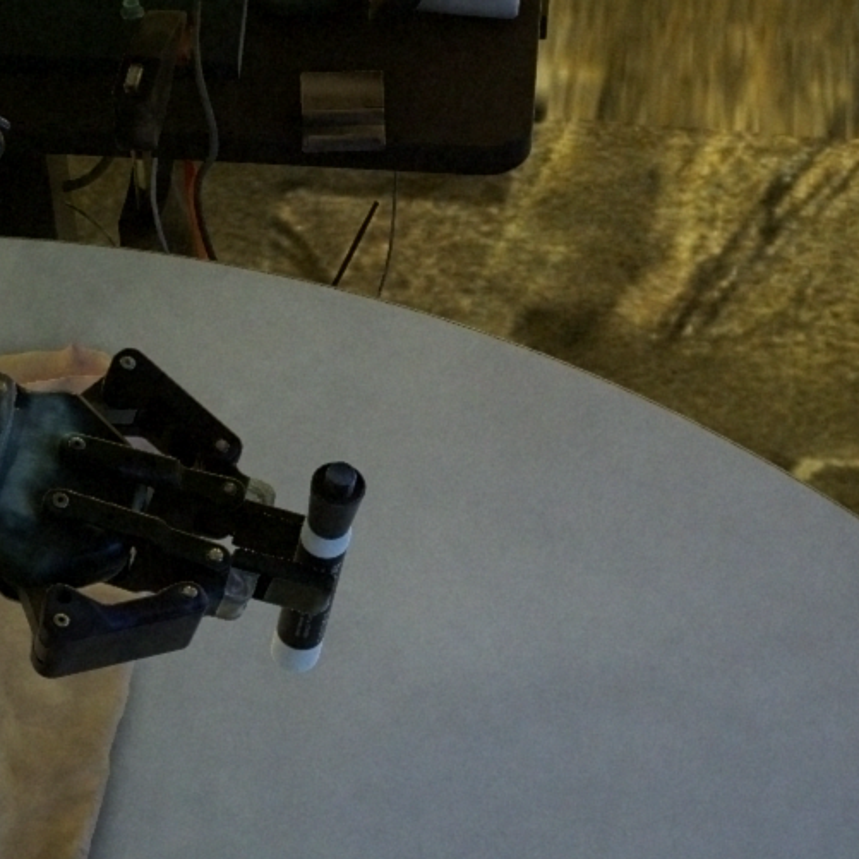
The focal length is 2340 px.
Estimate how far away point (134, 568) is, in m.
0.823
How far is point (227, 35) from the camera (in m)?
1.267
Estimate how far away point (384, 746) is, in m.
0.997
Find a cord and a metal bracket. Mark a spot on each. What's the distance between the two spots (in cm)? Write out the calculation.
Cord: pixel (196, 9), depth ≈ 123.6 cm
Metal bracket: pixel (333, 127), depth ≈ 122.7 cm
Gap in the image plane ≈ 9.7 cm
Depth gap = 123.6 − 122.7 = 0.9 cm
Total distance = √(gap in the image plane² + depth gap²) = √(9.7² + 0.9²) = 9.7 cm
